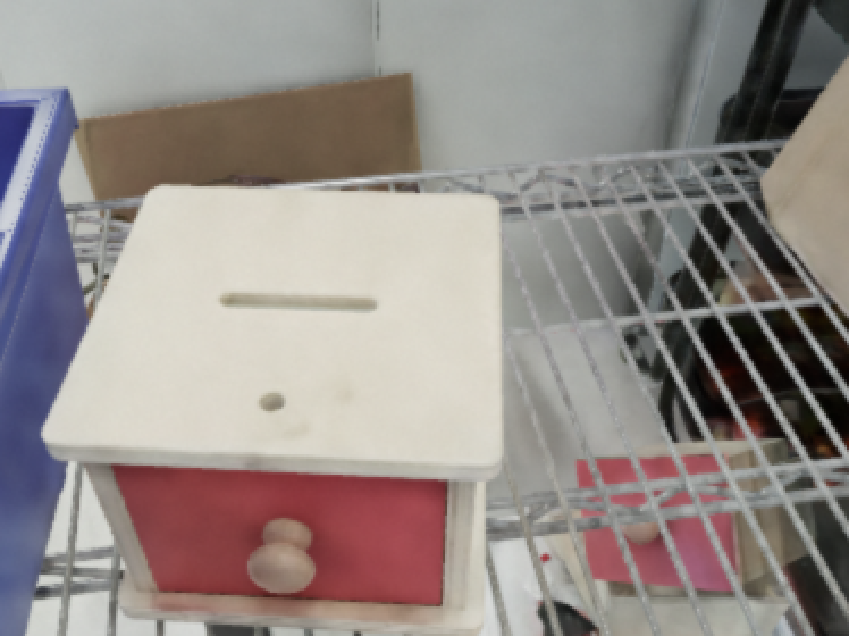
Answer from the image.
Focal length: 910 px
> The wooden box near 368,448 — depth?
11 in
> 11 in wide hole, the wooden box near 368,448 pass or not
yes
